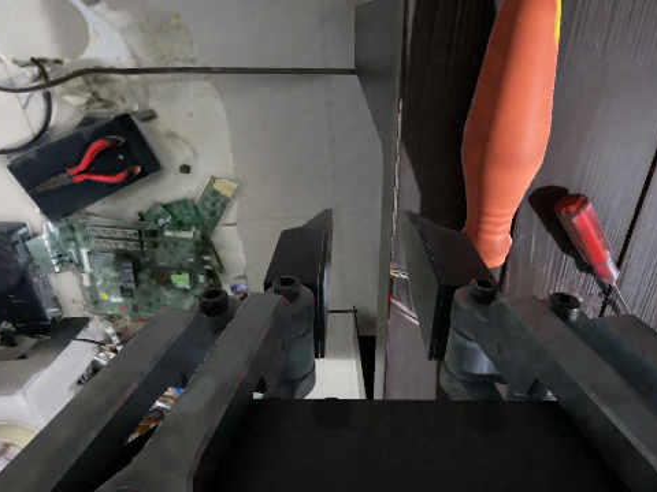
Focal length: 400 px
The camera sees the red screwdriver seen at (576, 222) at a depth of seventeen centimetres.
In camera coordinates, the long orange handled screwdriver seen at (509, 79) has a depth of thirteen centimetres.
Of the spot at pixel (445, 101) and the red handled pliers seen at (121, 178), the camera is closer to the spot at pixel (445, 101).
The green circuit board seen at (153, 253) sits fifty-eight centimetres from the camera.
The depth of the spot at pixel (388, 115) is twenty-three centimetres.
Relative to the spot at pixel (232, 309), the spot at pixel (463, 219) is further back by twelve centimetres.
